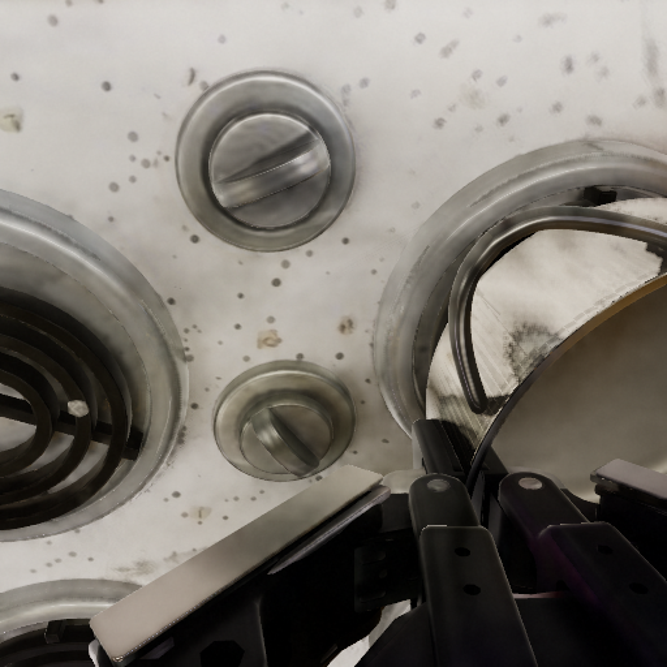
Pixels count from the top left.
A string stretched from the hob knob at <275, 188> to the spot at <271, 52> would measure 4 centimeters.
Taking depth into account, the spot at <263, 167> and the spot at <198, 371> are 8 centimeters apart.
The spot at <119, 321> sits 19 centimeters from the camera.
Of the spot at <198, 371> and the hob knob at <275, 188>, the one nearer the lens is the hob knob at <275, 188>.
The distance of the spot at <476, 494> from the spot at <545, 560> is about 4 centimeters.
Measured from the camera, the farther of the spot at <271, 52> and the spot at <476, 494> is the spot at <271, 52>.
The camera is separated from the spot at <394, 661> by 8 centimeters.
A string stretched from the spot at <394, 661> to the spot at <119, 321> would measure 14 centimeters.
